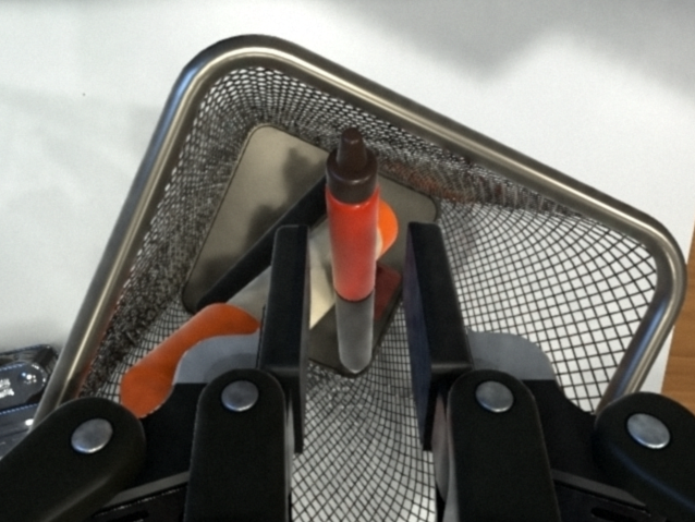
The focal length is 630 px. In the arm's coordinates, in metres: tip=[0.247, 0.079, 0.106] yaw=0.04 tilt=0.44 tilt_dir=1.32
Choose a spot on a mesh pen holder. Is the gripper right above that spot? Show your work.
Mesh pen holder: pixel (280, 174)
Spot straight below the gripper: (352, 257)
Offset right in the image ≈ -0.012 m
Offset up in the image ≈ 0.007 m
Image right, in the arm's axes = (cos(yaw), sin(yaw)) = (cos(0.04), sin(0.04)) = (0.999, 0.040)
Image up, in the arm's axes = (-sin(yaw), cos(yaw)) = (-0.040, 0.999)
Move = offset right · image right + offset up · image up = -0.012 · (0.999, 0.040) + 0.007 · (-0.040, 0.999) = (-0.012, 0.007) m
Goal = tip + move = (0.247, 0.079) + (-0.012, 0.007) = (0.235, 0.086) m
Length of the move = √((-0.012)² + 0.007²) = 0.014 m
Lined up (within 0.02 m)? 0.014 < 0.02, so yes
